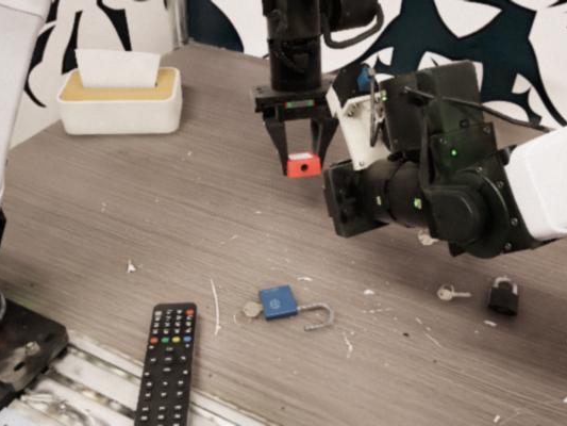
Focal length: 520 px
distance from the blue padlock at <278, 296> to the black remote control at <166, 407> is roughly 167 mm
In this image, the depth of the blue padlock at <278, 296> is roughly 577 mm.
The 3D distance between the spot at <288, 411> and the black padlock at <502, 298> comes to 274 mm.
Of the black padlock at <502, 298> and the black remote control at <166, 407>, the more distant from the viewpoint is the black padlock.
Between the spot at <80, 246> and the tissue box at <138, 115>, the one more in the foreground is the spot at <80, 246>.
The distance from the camera to the red padlock at <306, 163> is 612 mm.
From the camera's viewpoint, the farther of the spot at <288, 411> and the spot at <243, 269> is the spot at <243, 269>.
